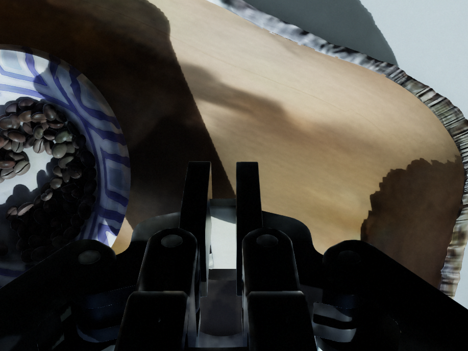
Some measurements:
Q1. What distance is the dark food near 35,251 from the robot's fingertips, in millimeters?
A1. ~198mm

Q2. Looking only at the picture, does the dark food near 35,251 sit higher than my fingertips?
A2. no

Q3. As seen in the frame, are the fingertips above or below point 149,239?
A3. above

